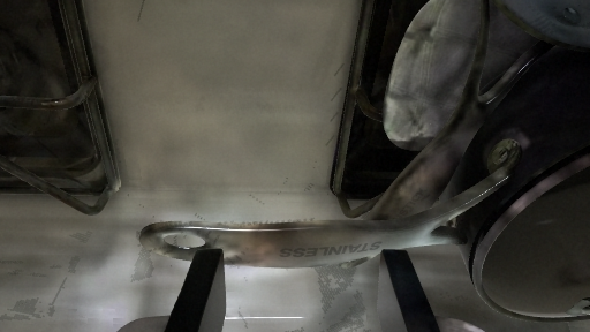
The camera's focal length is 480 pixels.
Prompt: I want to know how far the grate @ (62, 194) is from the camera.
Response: About 0.340 m

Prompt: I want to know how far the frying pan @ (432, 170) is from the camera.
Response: About 0.248 m

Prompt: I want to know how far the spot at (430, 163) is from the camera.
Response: About 0.246 m

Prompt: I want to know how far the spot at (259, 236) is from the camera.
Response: About 0.194 m

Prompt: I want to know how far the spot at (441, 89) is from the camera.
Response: About 0.287 m

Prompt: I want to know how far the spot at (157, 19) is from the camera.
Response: About 0.295 m

